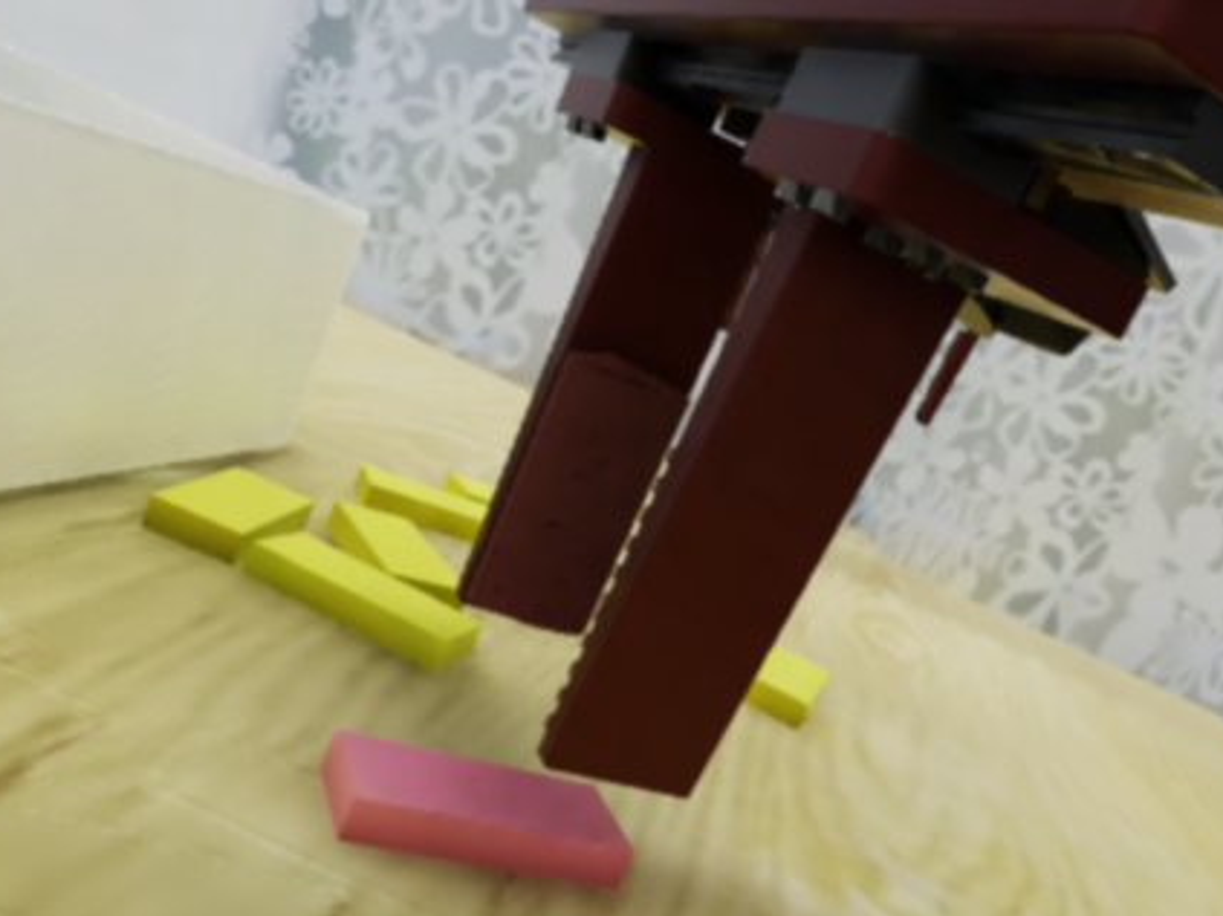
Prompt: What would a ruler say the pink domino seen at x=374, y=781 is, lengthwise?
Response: 1.9 inches

